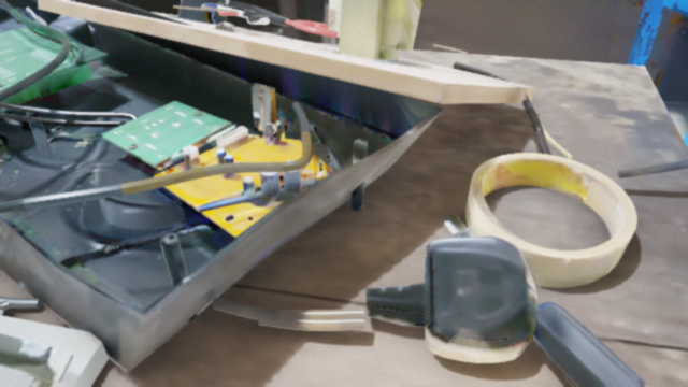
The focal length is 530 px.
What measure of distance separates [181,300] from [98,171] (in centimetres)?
17.3

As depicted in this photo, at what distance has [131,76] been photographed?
0.437 m

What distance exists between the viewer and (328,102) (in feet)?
1.105

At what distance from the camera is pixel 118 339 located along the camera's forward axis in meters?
0.212

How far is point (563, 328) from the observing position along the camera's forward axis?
22.0 cm

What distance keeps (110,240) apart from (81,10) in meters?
0.216

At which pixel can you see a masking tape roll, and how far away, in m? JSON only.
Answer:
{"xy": [491, 178], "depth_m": 0.316}

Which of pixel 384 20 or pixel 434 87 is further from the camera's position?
pixel 384 20

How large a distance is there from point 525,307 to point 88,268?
0.705 feet

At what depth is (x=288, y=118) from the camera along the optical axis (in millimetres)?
368

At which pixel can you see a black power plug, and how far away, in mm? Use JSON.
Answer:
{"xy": [470, 299], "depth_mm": 233}

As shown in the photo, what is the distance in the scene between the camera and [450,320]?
0.226m

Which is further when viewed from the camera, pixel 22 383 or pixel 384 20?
pixel 384 20

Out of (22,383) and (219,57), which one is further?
(219,57)

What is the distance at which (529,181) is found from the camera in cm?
32.6

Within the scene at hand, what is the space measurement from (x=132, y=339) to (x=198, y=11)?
349 mm

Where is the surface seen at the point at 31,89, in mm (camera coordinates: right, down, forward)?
(-215, -72, 365)

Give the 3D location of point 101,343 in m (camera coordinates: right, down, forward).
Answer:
(-0.105, 0.065, 0.229)

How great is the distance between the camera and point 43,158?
349mm

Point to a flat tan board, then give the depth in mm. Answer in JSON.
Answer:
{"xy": [358, 51], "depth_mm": 350}
